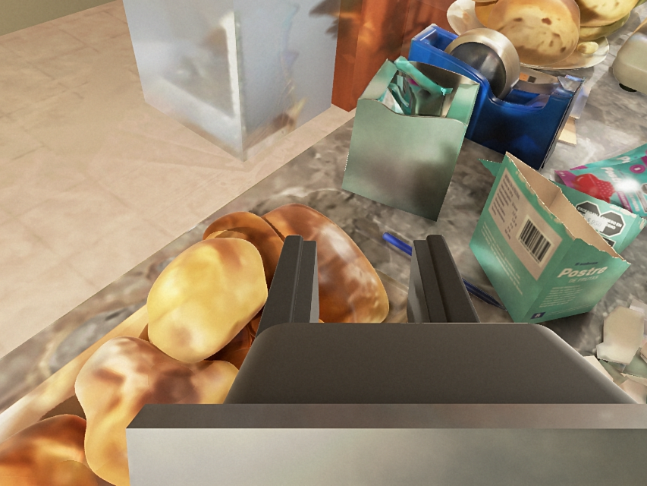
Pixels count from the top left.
From the pale green box at (425, 155) to the golden baked good at (216, 272) it is 0.246 meters.
Comparing how far the spot at (210, 367) and the pale green box at (425, 155) are from the camera, the nearer is the spot at (210, 367).
Measured from the camera, the open cardboard box at (540, 281) is 0.411 meters away.
The estimated depth of the spot at (573, 66) from the camera is 0.778 meters.
Of the golden baked good at (216, 272) and the spot at (421, 310), the lower depth value goes to the spot at (421, 310).
